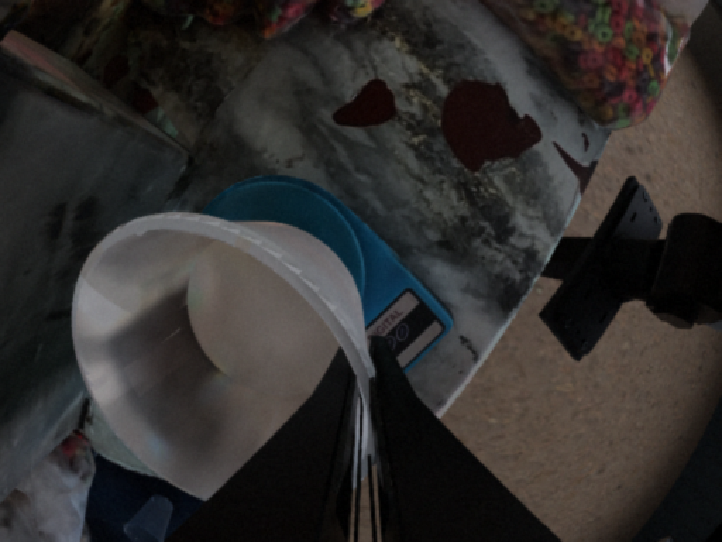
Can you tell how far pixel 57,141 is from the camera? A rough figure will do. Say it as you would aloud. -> Nine centimetres
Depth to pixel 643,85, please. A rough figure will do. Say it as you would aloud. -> Eighteen centimetres
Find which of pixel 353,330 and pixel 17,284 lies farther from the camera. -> Pixel 17,284
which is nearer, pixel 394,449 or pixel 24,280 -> Pixel 394,449
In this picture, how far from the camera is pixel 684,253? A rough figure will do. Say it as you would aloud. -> Fifteen centimetres
